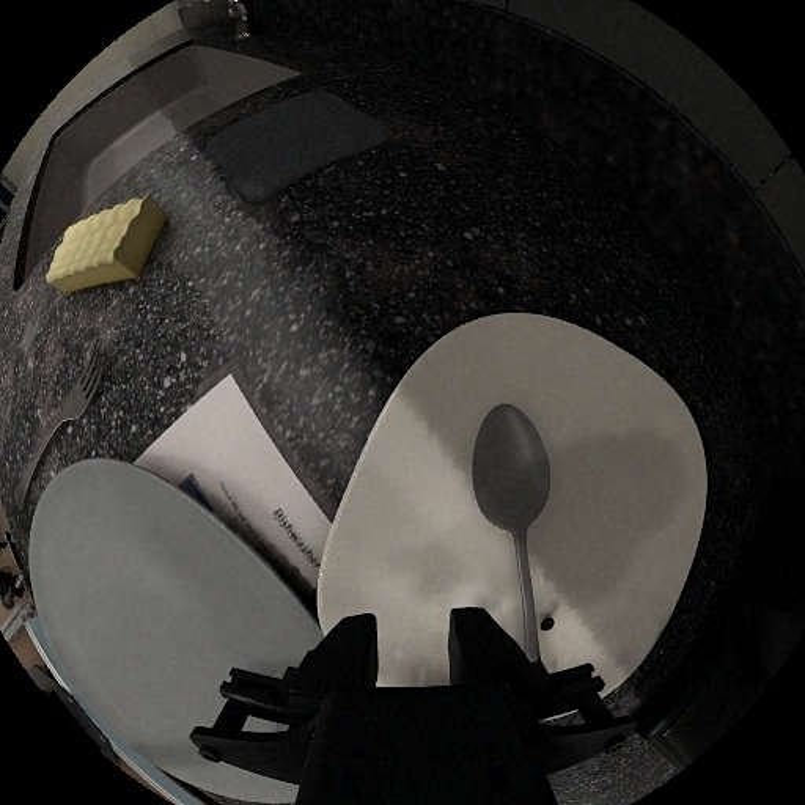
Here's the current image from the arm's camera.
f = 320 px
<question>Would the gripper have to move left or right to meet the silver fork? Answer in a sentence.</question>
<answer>For alignment with the silver fork, the direction of travel is left.</answer>
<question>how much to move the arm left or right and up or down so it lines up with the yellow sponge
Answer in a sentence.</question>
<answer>To face the yellow sponge head-on, the hand should translate 0.179m to the left and 0.193m up.</answer>
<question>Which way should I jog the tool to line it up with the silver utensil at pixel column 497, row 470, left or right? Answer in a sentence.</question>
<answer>In the photo, the silver utensil at pixel column 497, row 470 is found to the right of the gripper.</answer>
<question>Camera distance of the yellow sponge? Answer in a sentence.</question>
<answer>The yellow sponge sits 0.127m from the camera.</answer>
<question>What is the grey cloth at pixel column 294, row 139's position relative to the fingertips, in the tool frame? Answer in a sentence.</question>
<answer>My fingers reach the grey cloth once I move 0.087m to the left, 0.285m up and 0.074m forward.</answer>
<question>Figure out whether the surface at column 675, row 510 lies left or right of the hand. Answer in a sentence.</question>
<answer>In this image, the surface at column 675, row 510 sits on the gripper's right.</answer>
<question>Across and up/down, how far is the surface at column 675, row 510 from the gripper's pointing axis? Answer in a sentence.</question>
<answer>The sideways and vertical offset from the gripper's axis to the surface at column 675, row 510 is 0.161m to the right and 0.016m up.</answer>
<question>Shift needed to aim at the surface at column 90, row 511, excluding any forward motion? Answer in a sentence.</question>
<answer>Centering the claw on the surface at column 90, row 511 means moving it 0.187m to the left and 0.017m up.</answer>
